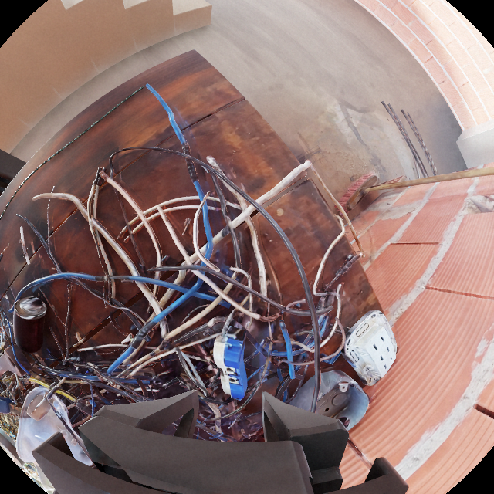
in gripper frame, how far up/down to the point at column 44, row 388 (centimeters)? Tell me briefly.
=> It's 6.3 centimetres down in the gripper's frame.
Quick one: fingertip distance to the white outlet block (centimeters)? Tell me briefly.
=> That's about 17.4 centimetres.
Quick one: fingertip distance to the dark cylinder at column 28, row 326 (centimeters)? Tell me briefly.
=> That's about 20.7 centimetres.
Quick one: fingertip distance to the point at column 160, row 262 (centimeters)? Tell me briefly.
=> That's about 12.8 centimetres.
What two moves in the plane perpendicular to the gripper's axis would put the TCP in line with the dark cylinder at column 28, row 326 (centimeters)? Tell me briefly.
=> You'd move 20.5 centimetres left and 2.0 centimetres up.
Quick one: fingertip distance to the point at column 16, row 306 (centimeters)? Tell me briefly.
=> That's about 22.9 centimetres.
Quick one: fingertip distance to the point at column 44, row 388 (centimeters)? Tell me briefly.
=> That's about 23.2 centimetres.
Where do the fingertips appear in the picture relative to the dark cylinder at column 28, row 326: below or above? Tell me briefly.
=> The fingertips appear below the dark cylinder at column 28, row 326 in the picture.
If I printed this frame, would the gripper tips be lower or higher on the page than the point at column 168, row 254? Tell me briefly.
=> In the frame, the gripper tips appear lower than the point at column 168, row 254.
